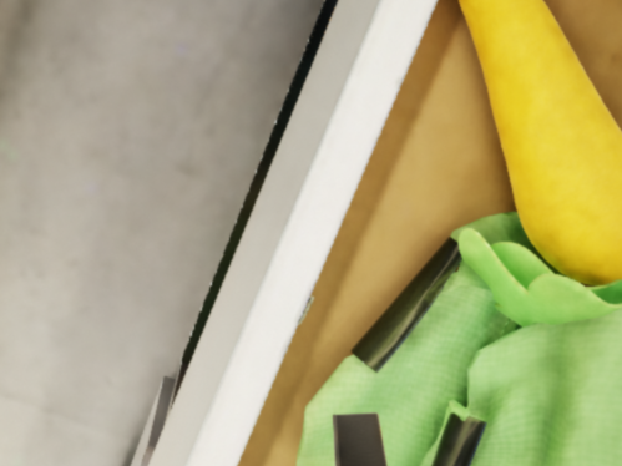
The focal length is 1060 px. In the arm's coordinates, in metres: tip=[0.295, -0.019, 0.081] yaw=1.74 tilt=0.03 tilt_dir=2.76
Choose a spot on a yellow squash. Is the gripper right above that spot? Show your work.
Yellow squash: at (537, 100)
Where the gripper would land: (387, 234)
Gap right in the picture ≈ 0.041 m
Gap up in the picture ≈ 0.043 m
Picture right, in the arm's axes = (cos(yaw), sin(yaw)) = (cos(1.74), sin(1.74)) = (-0.168, 0.986)
Picture up, in the arm's axes = (-sin(yaw), cos(yaw)) = (-0.986, -0.168)
Move = gap right * picture right + gap up * picture up = 0.041 * (-0.168, 0.986) + 0.043 * (-0.986, -0.168) = (-0.049, 0.033) m
New position = tip + move = (0.295, -0.019) + (-0.049, 0.033) = (0.246, 0.014) m
Distance to move = sqrt((-0.049)^2 + 0.033^2) = 0.059 m
Lined up (within 0.02 m)? 0.059 >= 0.02, so no
